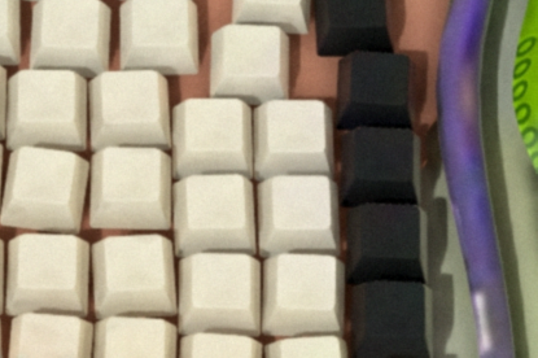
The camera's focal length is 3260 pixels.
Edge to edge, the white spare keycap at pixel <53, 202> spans 0.7 inches.
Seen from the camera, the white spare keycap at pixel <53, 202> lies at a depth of 27.6 inches.
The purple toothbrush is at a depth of 28.5 inches.
